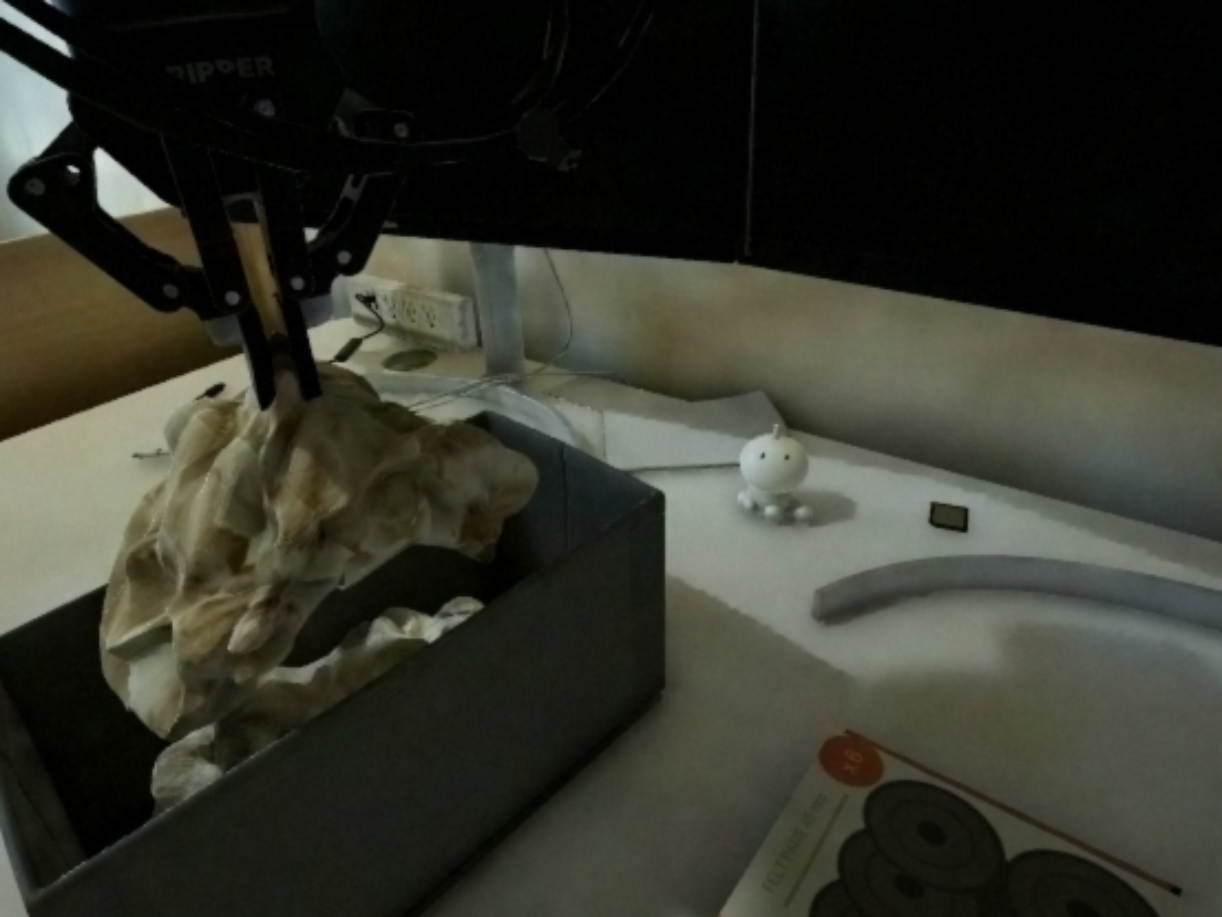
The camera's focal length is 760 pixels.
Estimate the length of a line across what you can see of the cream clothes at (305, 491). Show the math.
Physical span ~ 15.6 cm
Endpoints: (101, 611), (432, 417)
Span in pixels = sqrt((432 - 101)**2 + (611 - 417)**2) = 384 px
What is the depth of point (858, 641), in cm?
44.9
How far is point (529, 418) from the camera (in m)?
0.751
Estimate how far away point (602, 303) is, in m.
0.799
